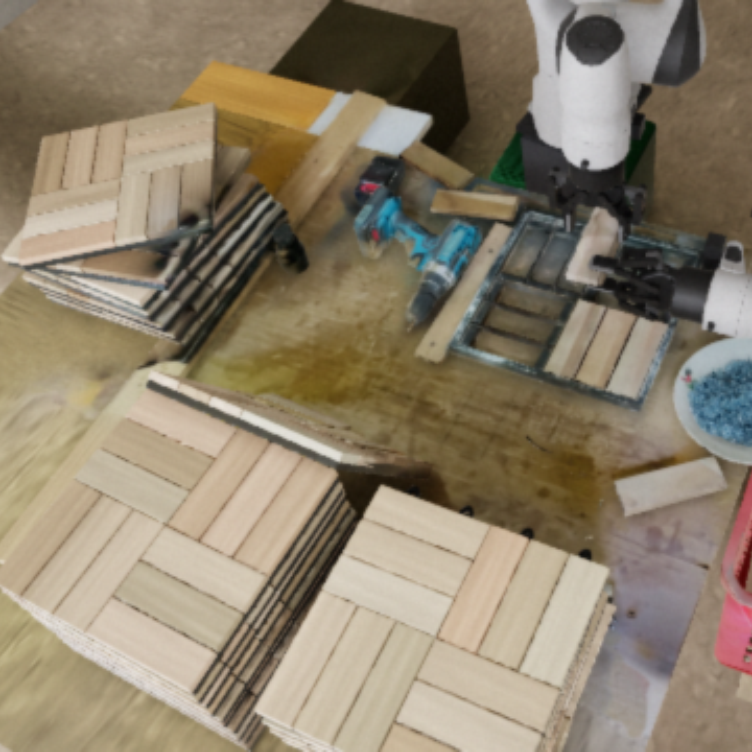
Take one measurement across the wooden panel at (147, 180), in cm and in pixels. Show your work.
Real size: about 29.8 cm
Opposite edges: (29, 205), (217, 166)
Apparent size = sqrt((217 - 29)^2 + (205 - 166)^2) = 192 px
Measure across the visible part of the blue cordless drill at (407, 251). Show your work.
Real size: about 19.5 cm
Opposite edges: (357, 215), (452, 284)
Apparent size = sqrt((452 - 357)^2 + (284 - 215)^2) = 117 px
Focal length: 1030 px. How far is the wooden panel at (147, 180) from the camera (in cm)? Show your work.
Distance from the camera = focal length * real size / apparent size = 1030 * 29.8 / 192 = 159.9 cm
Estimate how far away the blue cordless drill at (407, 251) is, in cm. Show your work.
Distance from the camera = focal length * real size / apparent size = 1030 * 19.5 / 117 = 171.7 cm
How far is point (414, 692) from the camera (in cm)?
108.5
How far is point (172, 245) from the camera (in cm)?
153.9
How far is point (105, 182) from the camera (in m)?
1.608
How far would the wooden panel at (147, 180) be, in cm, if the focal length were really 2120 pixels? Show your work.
Distance from the camera = focal length * real size / apparent size = 2120 * 29.8 / 192 = 329.0 cm
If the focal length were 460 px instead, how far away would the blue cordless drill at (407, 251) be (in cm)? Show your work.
Distance from the camera = focal length * real size / apparent size = 460 * 19.5 / 117 = 76.7 cm
